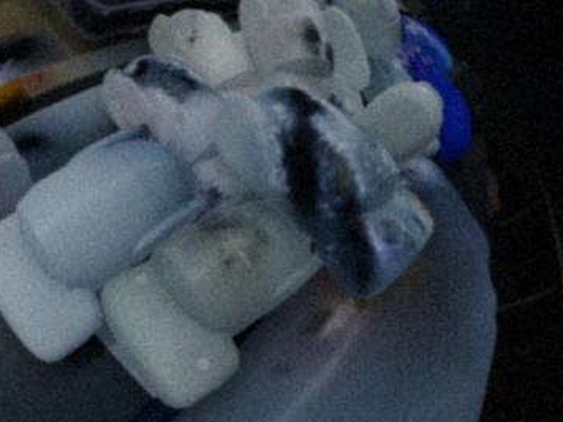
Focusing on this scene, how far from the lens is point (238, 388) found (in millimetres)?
174

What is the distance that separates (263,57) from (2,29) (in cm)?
36.5

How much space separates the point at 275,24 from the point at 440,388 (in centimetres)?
37.3

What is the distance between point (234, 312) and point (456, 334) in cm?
23.0

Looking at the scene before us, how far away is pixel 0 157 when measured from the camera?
13.9 centimetres

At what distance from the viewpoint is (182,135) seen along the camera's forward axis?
0.234m

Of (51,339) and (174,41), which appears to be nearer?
(51,339)

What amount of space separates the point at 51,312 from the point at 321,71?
312 millimetres

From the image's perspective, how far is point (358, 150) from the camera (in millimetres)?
186

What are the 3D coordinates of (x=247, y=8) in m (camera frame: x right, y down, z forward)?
(-0.030, -0.228, 0.297)

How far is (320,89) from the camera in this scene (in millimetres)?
300

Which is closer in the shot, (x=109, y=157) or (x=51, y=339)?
(x=51, y=339)

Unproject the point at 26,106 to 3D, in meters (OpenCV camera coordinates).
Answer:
(-0.248, -0.108, 0.220)

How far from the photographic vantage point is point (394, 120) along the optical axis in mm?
322

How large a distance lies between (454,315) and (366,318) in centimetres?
13.7

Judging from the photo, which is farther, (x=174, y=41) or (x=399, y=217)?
(x=174, y=41)

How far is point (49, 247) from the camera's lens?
0.139 meters

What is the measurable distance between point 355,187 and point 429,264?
154mm

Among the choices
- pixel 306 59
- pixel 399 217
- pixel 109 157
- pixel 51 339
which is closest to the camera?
pixel 51 339

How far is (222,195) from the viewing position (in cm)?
25.1

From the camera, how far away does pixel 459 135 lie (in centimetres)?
68.0

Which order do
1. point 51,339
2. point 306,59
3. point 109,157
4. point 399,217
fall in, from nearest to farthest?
point 51,339
point 109,157
point 399,217
point 306,59

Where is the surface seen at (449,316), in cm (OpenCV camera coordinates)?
(16.5, 9.9, 25.8)
